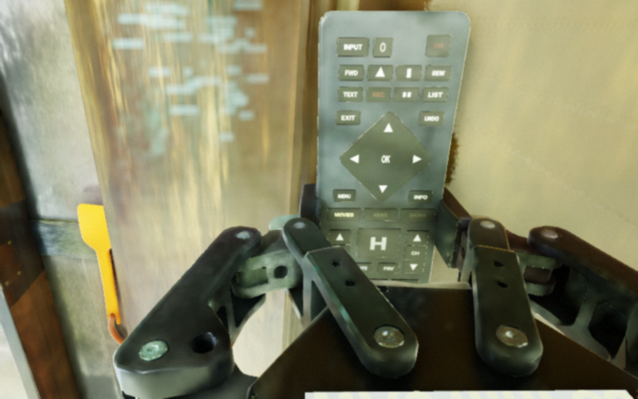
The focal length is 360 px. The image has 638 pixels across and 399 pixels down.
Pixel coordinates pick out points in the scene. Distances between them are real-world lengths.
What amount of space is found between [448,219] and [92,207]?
0.58 meters

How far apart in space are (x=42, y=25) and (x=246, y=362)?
19.98 inches

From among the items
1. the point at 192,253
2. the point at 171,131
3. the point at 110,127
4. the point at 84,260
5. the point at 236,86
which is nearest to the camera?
the point at 236,86

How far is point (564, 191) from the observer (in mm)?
173

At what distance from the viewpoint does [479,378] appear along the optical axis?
2.84 inches

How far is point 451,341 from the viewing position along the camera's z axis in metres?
0.08

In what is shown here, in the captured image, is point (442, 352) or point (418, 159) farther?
point (418, 159)

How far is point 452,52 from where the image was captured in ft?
0.42

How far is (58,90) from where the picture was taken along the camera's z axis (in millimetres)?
507

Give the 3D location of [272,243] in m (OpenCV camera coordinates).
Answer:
(-0.016, 0.015, 0.123)

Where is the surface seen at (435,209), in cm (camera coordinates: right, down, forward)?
(4.9, 0.4, 15.1)

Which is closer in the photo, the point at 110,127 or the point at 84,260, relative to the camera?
the point at 110,127

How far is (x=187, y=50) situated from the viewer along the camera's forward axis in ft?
0.69

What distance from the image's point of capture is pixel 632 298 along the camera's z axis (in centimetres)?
9.3

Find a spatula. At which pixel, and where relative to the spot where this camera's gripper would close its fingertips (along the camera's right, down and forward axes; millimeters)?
(96, 229), offset (-380, 48, 406)

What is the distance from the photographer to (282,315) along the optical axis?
0.21m

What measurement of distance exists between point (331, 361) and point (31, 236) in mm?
710

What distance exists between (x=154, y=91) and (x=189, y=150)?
55 mm
